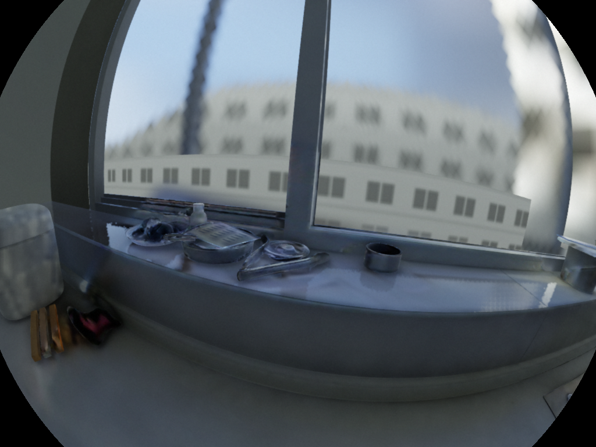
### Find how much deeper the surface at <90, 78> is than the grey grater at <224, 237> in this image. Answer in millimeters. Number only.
118

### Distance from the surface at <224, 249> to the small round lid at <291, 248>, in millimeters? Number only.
114

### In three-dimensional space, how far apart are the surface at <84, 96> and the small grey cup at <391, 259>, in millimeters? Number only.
1123

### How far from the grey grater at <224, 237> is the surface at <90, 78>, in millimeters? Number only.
893

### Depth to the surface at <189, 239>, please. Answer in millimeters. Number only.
311

